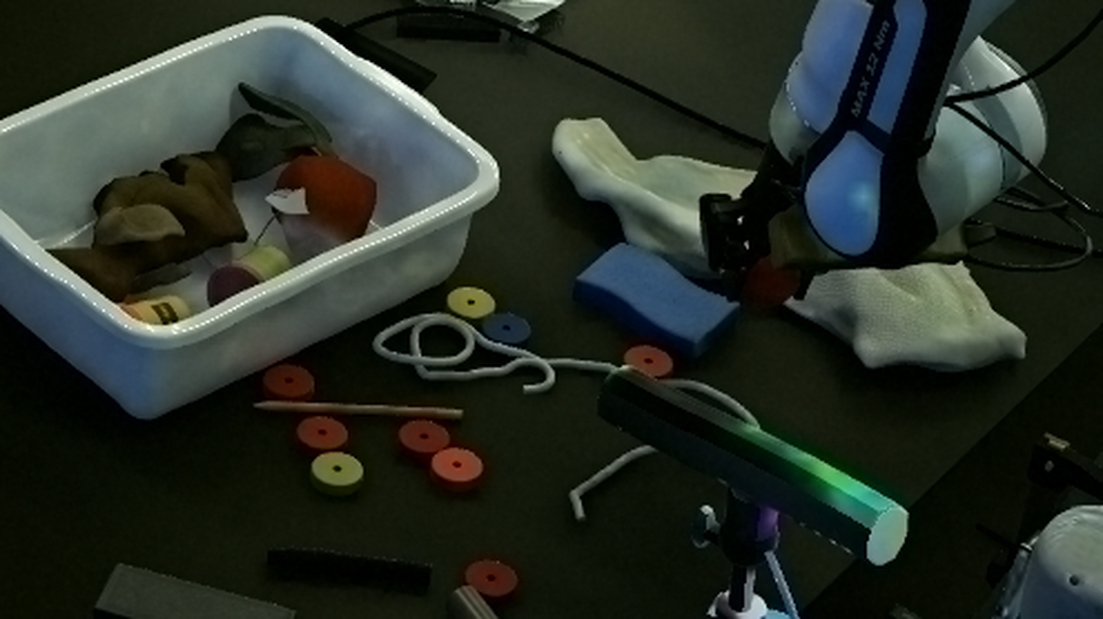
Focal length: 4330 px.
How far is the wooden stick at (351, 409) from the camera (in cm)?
311.3
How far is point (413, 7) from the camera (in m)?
3.537
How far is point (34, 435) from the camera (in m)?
3.065
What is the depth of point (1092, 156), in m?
3.499
